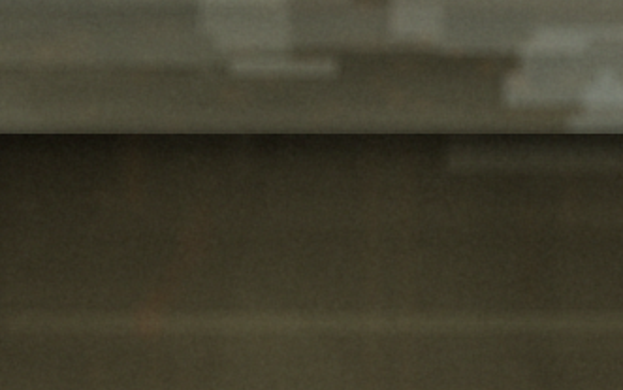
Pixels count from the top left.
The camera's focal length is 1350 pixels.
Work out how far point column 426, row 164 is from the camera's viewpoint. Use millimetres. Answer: Around 357 mm.
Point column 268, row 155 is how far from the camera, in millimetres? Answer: Around 358 mm.
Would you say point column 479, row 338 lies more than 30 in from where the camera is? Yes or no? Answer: No.
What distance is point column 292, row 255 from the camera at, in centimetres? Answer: Around 35.4 cm.
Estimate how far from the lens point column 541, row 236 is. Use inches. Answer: Around 13.9 in.
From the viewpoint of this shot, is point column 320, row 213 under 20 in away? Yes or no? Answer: Yes.
